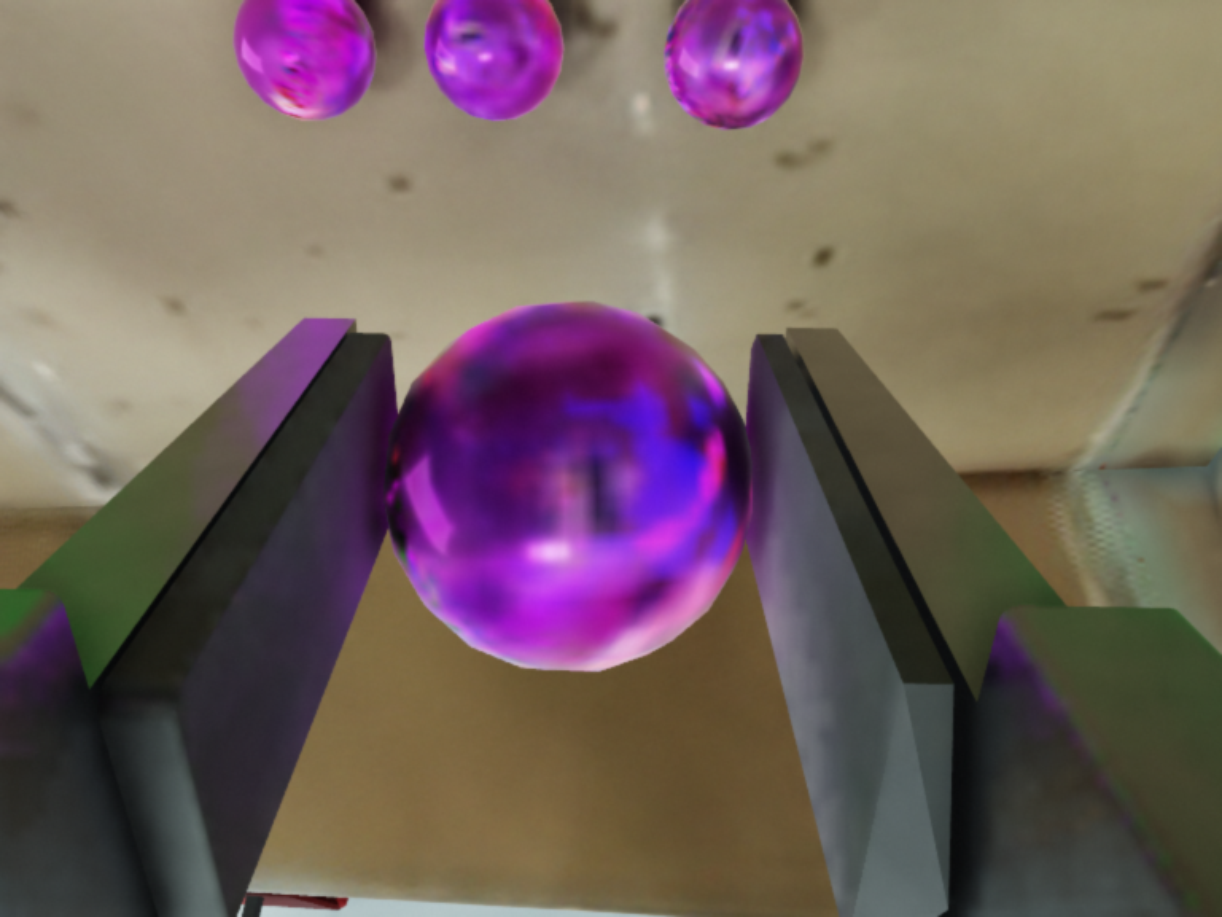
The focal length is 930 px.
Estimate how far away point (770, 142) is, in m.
0.236
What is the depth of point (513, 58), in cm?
19.0
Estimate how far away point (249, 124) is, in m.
0.241
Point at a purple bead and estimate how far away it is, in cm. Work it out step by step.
Location: (546, 535)
Endpoints: (383, 486), (752, 486)
Span in the image = 752 - 383 = 369 px
Real span ≈ 2.7 cm
Distance from the camera = focal length · real span / span in the image = 930 · 2.7 / 369 = 6.8 cm
